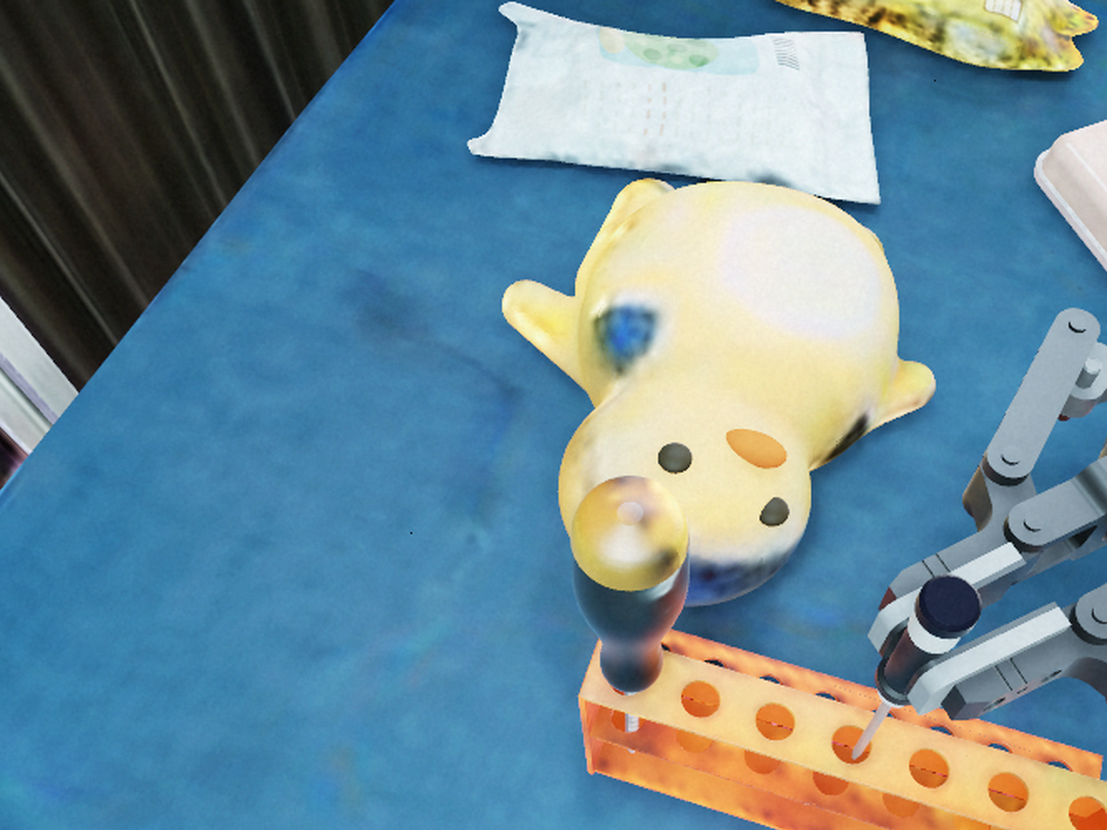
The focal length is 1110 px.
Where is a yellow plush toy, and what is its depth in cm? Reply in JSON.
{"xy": [747, 346], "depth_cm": 42.5}
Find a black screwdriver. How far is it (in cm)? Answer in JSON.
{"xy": [619, 551], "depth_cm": 25.3}
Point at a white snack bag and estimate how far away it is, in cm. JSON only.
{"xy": [818, 112], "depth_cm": 56.7}
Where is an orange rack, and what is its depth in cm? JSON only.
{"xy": [1006, 800], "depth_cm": 37.9}
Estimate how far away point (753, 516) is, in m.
0.408
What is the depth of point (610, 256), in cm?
46.1
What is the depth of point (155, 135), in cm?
68.9
